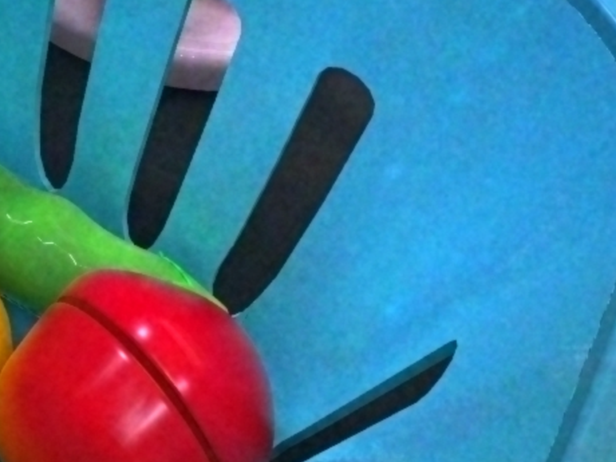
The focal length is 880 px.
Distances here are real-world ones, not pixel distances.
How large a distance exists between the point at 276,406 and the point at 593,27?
11.7cm

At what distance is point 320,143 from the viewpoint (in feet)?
0.922

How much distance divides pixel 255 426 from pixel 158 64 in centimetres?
8.1

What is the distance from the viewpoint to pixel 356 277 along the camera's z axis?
0.185m

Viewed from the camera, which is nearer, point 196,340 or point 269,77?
point 196,340

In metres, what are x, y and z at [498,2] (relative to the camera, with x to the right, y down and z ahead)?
(0.031, -0.037, 0.144)

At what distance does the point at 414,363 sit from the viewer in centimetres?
15.1

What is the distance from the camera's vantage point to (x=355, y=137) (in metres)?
0.288

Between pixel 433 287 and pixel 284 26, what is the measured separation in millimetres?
57

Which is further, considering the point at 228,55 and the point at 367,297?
the point at 228,55

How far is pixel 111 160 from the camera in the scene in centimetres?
21.3

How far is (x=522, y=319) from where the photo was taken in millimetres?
121

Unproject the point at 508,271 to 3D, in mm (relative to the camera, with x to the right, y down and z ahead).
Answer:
(32, 6, 140)

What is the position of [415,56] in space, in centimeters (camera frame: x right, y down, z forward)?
(1.9, -3.1, 15.7)

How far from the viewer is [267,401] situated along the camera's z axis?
0.547 feet

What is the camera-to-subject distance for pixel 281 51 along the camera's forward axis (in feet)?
0.566

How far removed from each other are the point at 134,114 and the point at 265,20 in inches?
1.81

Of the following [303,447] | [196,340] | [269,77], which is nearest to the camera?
[196,340]

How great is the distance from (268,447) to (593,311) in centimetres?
8.2

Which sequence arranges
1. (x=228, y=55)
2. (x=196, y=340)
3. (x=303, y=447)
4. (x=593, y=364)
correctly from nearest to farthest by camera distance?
(x=593, y=364) → (x=196, y=340) → (x=303, y=447) → (x=228, y=55)

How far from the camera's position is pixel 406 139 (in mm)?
166

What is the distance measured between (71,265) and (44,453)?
5.5 cm

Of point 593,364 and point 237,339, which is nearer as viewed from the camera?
point 593,364
